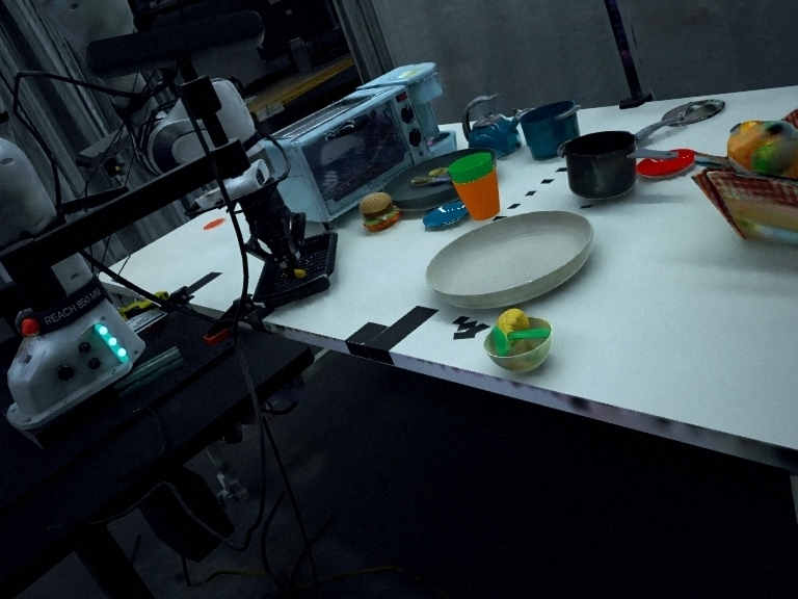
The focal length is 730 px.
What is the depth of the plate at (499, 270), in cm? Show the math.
Real size ≈ 24.8 cm
Opposite edges: (430, 287), (593, 233)
Size in pixels = sqrt((593 - 430)^2 + (287 - 233)^2) = 172 px
Distance from the camera = focal length * real size / size in pixels = 730 * 24.8 / 172 = 105.3 cm
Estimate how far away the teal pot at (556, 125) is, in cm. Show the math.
Real size ≈ 10.7 cm
Opposite edges: (524, 137), (578, 125)
Size in pixels = sqrt((578 - 524)^2 + (137 - 125)^2) = 55 px
Distance from the camera = focal length * real size / size in pixels = 730 * 10.7 / 55 = 142.0 cm
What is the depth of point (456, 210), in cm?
138.1
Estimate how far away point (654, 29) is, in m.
1.763
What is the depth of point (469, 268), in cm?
113.3
